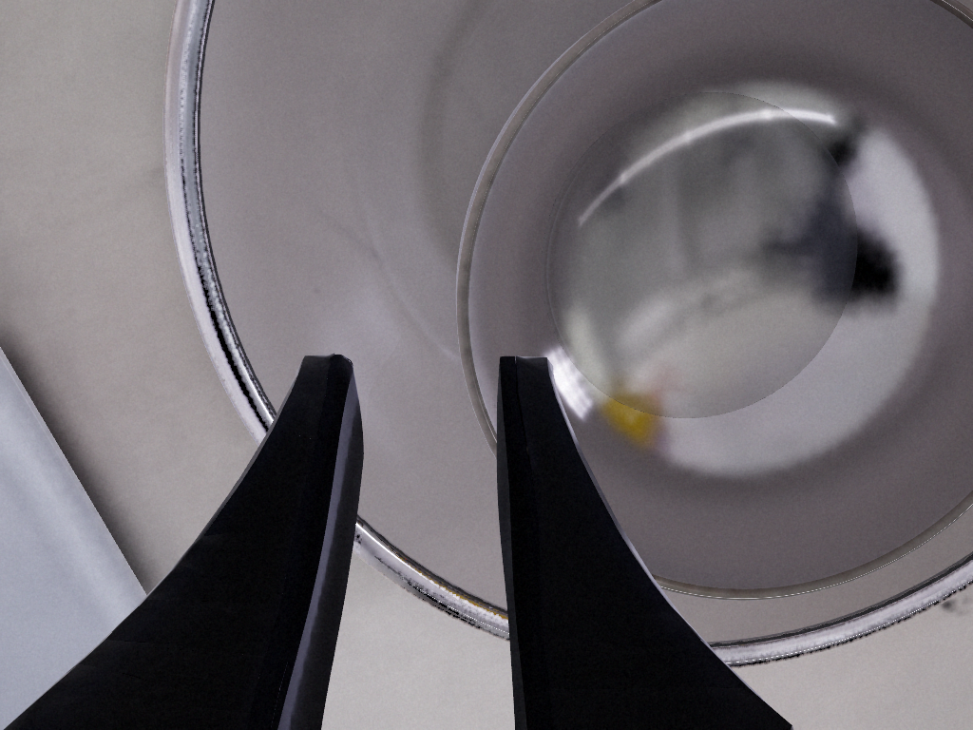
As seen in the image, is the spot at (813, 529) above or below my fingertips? In the image, the spot at (813, 529) is below the fingertips.
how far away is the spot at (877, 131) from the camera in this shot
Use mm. That's 259 mm.
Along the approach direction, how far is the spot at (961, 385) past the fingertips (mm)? Something like 81 mm.
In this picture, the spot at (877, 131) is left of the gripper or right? Right for the spot at (877, 131).
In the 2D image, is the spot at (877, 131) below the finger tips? No.
